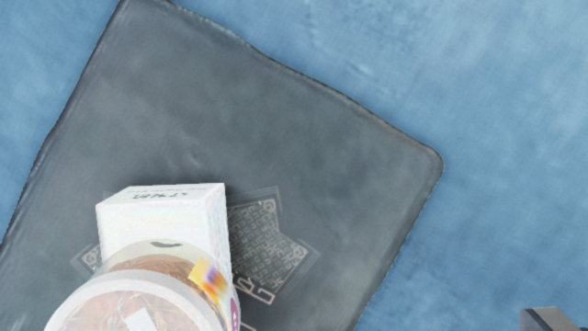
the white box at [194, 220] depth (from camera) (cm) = 34
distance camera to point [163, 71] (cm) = 39
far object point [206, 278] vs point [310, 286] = point [310, 286]
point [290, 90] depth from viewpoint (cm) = 39
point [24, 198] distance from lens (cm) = 40
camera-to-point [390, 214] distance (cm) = 40
